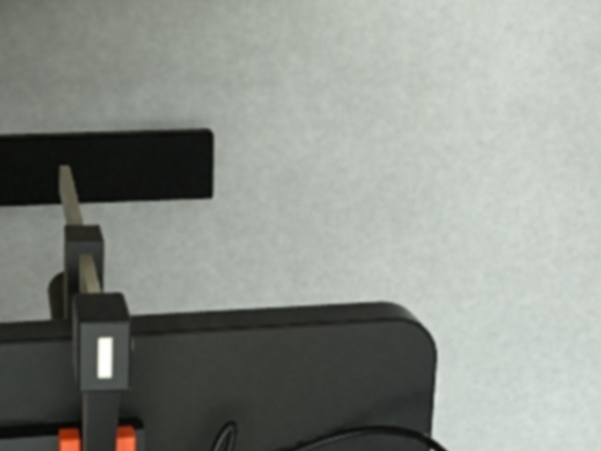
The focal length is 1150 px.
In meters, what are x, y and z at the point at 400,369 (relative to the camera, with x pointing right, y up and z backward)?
(0.047, -0.068, -0.551)

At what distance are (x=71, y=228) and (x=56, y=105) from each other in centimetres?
63.8

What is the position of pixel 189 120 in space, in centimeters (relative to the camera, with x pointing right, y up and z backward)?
(-11.7, 11.1, -121.4)

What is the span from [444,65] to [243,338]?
0.789m

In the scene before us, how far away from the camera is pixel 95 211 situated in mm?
1220

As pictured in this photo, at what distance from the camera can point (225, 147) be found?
123.2 cm

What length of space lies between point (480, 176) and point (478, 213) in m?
0.044

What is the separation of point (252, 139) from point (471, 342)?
36.9cm

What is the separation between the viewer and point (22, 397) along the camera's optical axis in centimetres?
50.9

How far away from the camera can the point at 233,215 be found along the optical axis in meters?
1.258

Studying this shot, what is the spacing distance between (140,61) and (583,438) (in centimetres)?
72.4

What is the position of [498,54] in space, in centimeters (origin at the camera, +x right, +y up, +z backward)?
(21.4, 18.5, -127.2)

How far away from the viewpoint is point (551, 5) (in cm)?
126.8

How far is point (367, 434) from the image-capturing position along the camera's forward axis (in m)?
0.544

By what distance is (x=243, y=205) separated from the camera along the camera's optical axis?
1.257m

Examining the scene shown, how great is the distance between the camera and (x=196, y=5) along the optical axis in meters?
1.179

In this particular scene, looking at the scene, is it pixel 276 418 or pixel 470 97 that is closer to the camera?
pixel 276 418

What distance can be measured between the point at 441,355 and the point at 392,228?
0.174 metres

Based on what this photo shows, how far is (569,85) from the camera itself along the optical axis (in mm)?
1302
